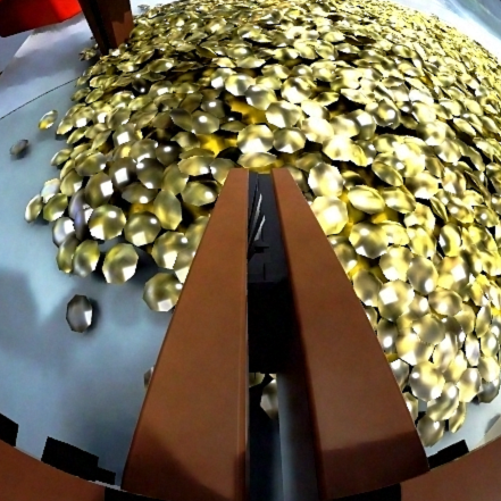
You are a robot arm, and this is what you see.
**Question:** Is the robot's tool lined up with point (x=166, y=27), allowing 3.6 cm of error?
Options: Yes | No
**Answer:** No

**Question:** Is the robot's tool lined up with point (x=384, y=155), allowing 3 cm of error?
Options: No | Yes
**Answer:** No

**Question:** How far are the fingers' ends from point (x=473, y=103)?
Options: 26.8 cm | 5.7 cm | 2.7 cm | 12.4 cm
**Answer:** 12.4 cm

**Question:** How far in the gripper's pointing direction does point (x=384, y=155) lie beyond the fingertips (cm)?
**Answer:** 2.6 cm

